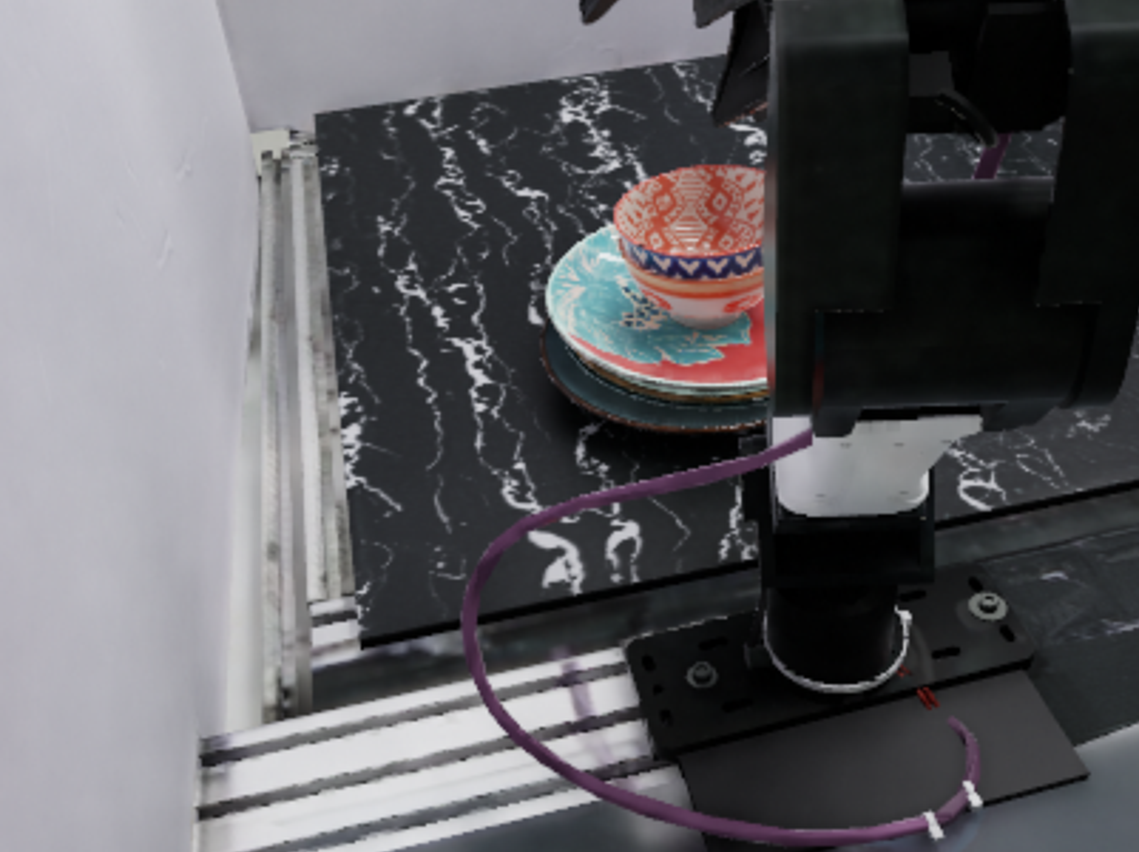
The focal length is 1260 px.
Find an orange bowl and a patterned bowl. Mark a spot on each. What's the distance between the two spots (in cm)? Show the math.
Orange bowl: pixel (748, 288), depth: about 78.1 cm
Patterned bowl: pixel (666, 214), depth: about 85.1 cm
Offset across the image: about 7.2 cm
Depth offset = 85.1 - 78.1 = 7.0 cm
Total distance = sqrt(offset across the image^2 + depth offset^2) = sqrt(7.2^2 + 7.0^2) = 10.0 cm
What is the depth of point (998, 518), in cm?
73.7
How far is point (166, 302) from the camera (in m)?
0.748
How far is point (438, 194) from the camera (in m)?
1.078
